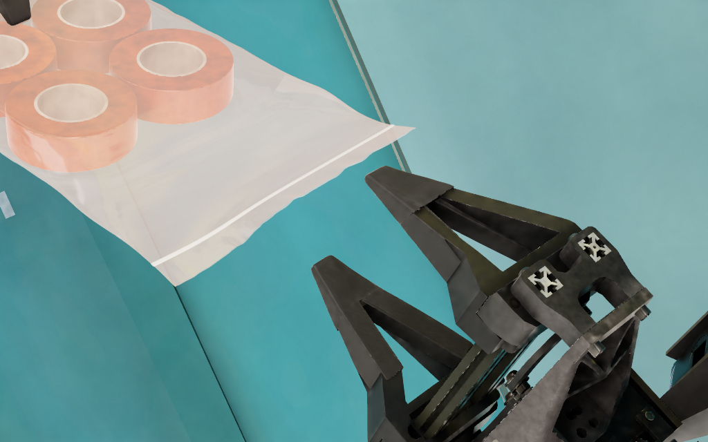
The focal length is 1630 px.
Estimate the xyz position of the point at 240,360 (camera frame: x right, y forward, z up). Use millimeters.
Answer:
(-79, 1131, -97)

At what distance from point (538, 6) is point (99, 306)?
36.3 centimetres

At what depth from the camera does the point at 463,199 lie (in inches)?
25.29

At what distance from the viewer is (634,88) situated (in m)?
1.093

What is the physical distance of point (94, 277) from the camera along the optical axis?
107.0 centimetres

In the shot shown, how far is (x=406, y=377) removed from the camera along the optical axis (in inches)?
48.07

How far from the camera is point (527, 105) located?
1.166m

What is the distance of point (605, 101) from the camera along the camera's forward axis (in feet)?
3.659

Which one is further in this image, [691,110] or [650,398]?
[691,110]

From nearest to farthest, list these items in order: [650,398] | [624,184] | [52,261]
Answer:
[650,398] → [52,261] → [624,184]

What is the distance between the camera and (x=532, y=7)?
1.127 m

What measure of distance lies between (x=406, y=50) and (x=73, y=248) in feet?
1.011

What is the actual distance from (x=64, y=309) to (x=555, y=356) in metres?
0.392

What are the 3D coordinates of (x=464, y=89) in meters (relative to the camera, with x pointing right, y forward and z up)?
(0.081, 1.200, 0.097)

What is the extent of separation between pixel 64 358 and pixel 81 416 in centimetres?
3.9

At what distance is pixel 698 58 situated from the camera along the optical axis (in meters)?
1.047

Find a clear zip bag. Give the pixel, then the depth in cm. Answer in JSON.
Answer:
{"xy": [162, 125], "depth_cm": 73.4}

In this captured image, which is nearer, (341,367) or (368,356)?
(368,356)
